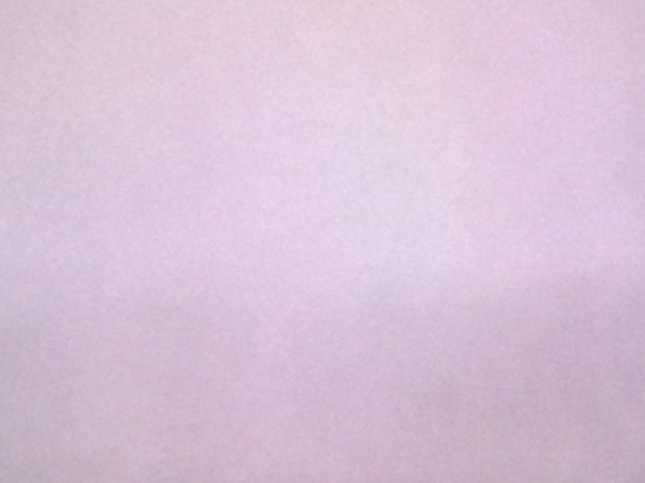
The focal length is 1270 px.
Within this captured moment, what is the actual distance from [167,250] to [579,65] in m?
0.08

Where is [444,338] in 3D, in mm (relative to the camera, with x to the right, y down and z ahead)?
(20, 16, 209)

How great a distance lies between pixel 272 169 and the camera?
22.0 centimetres

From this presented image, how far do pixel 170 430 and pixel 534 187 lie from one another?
0.07 metres

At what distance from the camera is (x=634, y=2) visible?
22.8 cm

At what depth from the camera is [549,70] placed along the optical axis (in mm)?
224

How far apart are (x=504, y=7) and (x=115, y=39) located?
0.07 meters

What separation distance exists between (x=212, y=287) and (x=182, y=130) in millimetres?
29

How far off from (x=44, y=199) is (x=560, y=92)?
0.09 metres

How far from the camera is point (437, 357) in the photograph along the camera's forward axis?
20.8 centimetres

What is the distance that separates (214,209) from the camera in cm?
21.8

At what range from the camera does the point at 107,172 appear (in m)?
0.22

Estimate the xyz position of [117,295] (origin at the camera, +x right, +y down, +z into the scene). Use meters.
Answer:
(-0.034, 0.009, 0.214)

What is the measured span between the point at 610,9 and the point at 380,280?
66 millimetres

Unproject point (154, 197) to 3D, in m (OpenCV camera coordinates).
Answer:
(-0.029, -0.008, 0.219)

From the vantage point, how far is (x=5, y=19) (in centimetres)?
23.2

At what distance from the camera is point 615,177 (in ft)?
0.71

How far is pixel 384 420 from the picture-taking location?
205 mm
